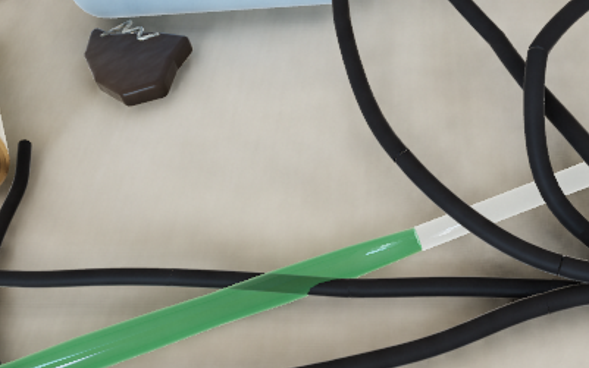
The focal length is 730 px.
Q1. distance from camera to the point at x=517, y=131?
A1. About 16.4 centimetres.

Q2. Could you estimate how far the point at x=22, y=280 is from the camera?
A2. Depth: 16.1 centimetres.

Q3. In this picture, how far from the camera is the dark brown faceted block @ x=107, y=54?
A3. Somewhere near 23.1 centimetres.

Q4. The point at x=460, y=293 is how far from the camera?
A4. 13.6 centimetres, roughly.

